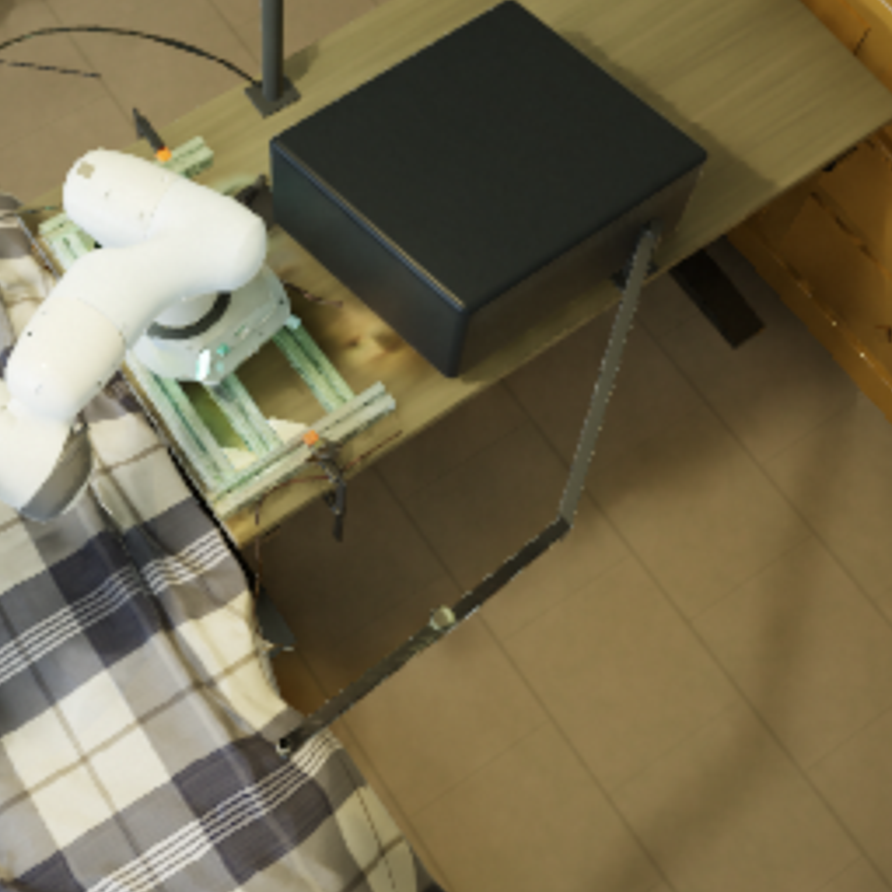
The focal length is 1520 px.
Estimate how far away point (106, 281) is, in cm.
167.6
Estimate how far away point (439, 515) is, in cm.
279.8
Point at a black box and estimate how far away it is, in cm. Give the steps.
Pixel: (515, 113)
Edges: (335, 277), (625, 84)
Apparent size = sqrt((625 - 335)^2 + (277 - 84)^2) = 348 px
True size ≈ 47.7 cm
Distance = focal length * true size / apparent size = 1520 * 47.7 / 348 = 208.3 cm
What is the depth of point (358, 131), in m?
2.037
